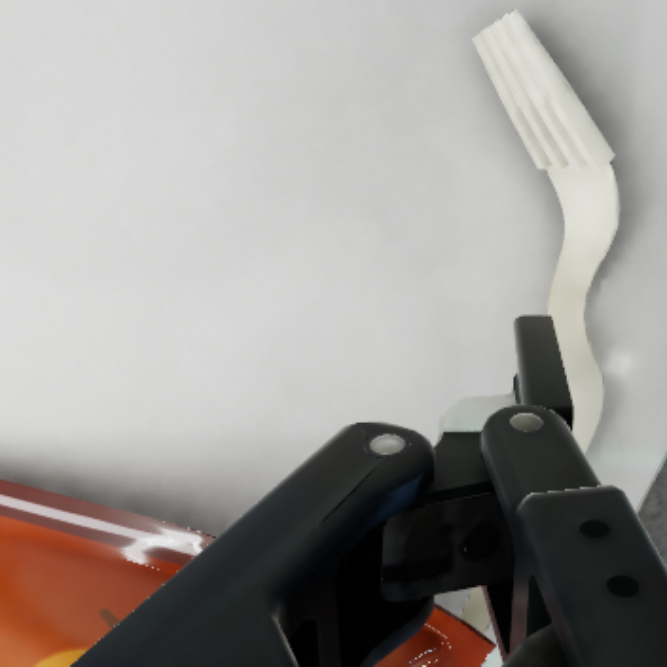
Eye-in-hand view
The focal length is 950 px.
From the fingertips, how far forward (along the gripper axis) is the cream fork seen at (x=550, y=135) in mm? 27 mm
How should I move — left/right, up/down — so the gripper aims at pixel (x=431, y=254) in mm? Left: 37 mm; up: 10 mm
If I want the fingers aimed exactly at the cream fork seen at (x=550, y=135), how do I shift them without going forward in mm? Left: 13 mm; up: 36 mm
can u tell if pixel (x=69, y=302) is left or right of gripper Left
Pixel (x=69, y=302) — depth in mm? 191 mm
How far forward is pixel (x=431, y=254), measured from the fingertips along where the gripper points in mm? 32 mm
